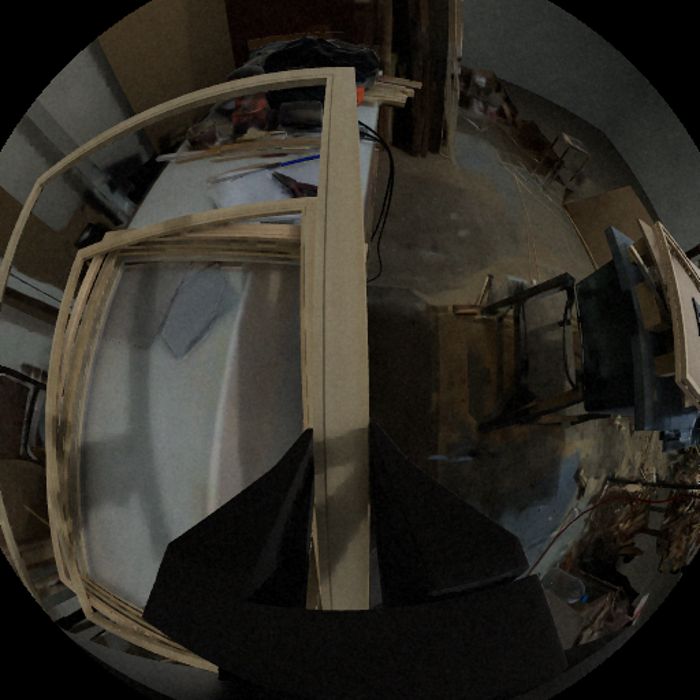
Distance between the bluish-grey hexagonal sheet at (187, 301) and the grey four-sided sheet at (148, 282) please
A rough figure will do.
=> 4 inches.
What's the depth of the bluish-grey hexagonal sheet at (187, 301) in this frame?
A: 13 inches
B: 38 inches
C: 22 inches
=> A
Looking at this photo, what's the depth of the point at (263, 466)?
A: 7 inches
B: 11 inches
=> B
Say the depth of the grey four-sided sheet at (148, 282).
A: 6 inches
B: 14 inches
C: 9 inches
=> B
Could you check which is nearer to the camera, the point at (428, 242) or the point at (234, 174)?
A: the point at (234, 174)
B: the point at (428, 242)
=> A
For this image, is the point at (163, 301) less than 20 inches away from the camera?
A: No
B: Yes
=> B
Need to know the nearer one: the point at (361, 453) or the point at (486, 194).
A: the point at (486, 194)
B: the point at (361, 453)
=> B
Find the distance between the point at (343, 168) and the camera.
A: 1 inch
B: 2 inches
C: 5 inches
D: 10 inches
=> C
